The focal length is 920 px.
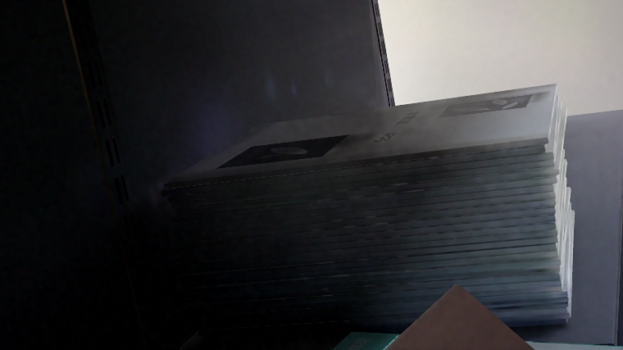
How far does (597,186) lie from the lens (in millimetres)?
828

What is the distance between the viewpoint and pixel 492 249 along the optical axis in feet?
1.768

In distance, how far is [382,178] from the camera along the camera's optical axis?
0.549 meters

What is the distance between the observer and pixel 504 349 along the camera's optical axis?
0.125 metres

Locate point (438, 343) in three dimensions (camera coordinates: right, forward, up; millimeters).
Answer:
(19, 136, -25)

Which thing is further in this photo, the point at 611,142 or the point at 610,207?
the point at 611,142

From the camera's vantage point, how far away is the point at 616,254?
65.2 cm

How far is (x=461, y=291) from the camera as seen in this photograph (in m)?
0.143

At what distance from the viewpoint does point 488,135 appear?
54.9cm

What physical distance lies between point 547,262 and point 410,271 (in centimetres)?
8.0

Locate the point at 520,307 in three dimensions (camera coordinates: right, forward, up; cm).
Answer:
(12.5, 55.2, -7.9)

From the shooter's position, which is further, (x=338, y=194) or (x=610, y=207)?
(x=610, y=207)

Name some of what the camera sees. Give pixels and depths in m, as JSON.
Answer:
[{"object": "stacked booklet", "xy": [443, 189], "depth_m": 0.536}]

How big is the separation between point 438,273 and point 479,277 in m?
0.025

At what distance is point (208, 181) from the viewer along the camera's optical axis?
581 millimetres

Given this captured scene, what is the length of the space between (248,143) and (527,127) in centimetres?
21.8

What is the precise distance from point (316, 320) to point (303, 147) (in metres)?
0.116

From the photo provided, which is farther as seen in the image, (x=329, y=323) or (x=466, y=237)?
(x=329, y=323)
